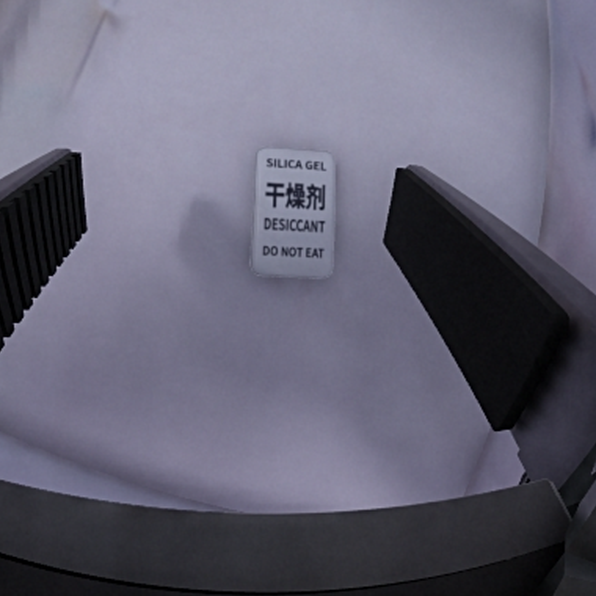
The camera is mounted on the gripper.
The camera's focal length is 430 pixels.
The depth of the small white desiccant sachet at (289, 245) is 14.3 cm.
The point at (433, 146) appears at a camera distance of 15.4 cm.
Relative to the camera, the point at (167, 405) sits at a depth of 14.6 cm.
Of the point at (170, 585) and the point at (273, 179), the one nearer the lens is the point at (170, 585).
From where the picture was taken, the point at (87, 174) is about 13.6 cm away.
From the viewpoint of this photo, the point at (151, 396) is 14.5 cm away.
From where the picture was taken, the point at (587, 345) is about 4.3 cm away.
